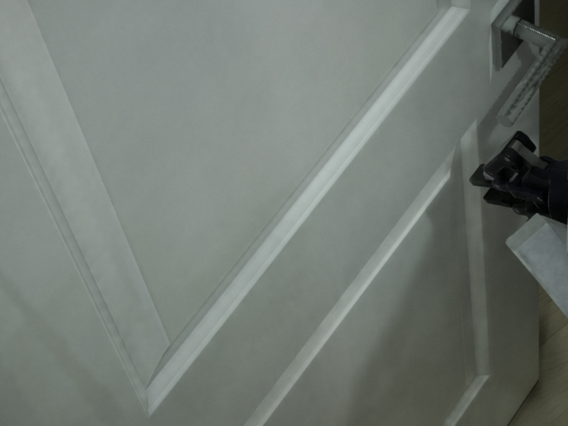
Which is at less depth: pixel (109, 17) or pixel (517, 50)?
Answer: Pixel (109, 17)
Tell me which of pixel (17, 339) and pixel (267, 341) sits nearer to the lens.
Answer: Pixel (17, 339)
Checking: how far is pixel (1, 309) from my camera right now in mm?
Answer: 1051 millimetres
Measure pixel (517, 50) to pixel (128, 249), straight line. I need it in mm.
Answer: 639 millimetres
